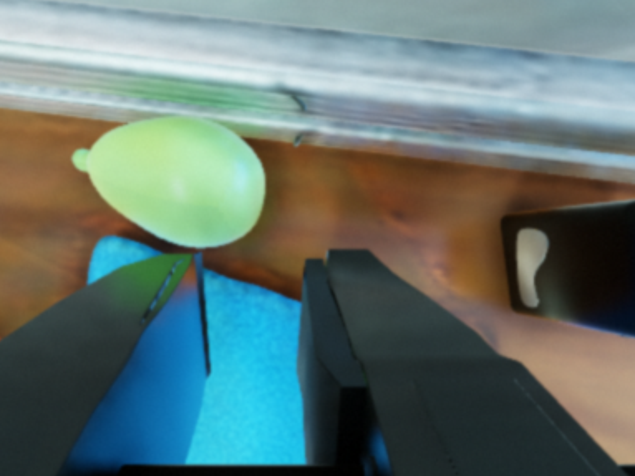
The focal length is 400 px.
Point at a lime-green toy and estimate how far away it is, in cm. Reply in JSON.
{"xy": [176, 179], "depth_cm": 7.6}
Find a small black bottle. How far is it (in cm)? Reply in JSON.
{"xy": [581, 267], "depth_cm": 7.7}
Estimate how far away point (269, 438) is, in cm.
9.9
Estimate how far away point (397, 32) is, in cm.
6.3
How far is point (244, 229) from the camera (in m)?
0.09
